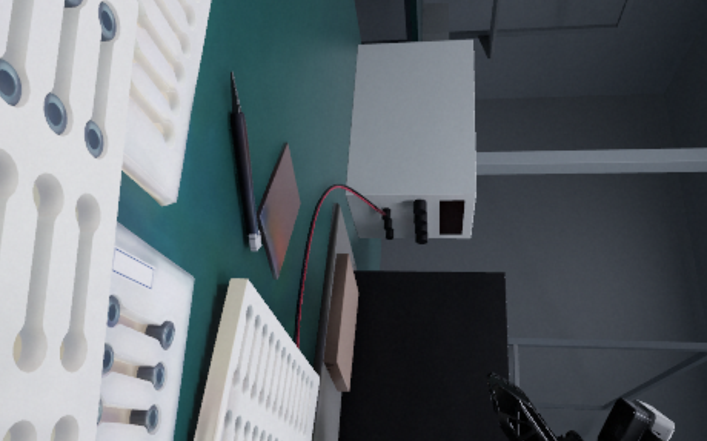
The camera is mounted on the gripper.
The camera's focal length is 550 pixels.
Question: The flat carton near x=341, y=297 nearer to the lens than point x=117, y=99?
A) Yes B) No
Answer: B

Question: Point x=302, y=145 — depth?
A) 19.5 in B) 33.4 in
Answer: A

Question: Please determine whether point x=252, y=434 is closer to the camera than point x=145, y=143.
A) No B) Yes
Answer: A

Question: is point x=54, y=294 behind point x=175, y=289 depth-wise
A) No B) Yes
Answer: A

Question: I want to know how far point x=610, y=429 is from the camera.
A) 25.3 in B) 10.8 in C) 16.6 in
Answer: C

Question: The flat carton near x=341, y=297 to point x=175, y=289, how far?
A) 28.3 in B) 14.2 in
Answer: B

